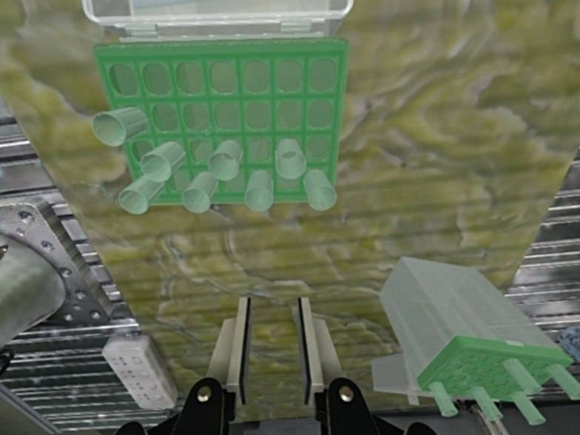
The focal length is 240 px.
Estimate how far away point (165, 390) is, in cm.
47.7
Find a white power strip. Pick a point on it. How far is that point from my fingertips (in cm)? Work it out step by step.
Where the fingertips would meet: at (274, 311), depth ≈ 11.8 cm
White power strip: at (146, 387), depth ≈ 47.0 cm
Ahead = object depth - fingertip depth = 47.0 - 11.8 = 35.2 cm
Right of the fingertips ≈ -24.2 cm
Down from the fingertips ≈ 29.9 cm
Straight-line distance = √(ahead² + right² + down²) = √(35.2² + (-24.2)² + 29.9²) = 52.1 cm
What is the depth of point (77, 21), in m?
0.22
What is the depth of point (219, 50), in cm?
11.6
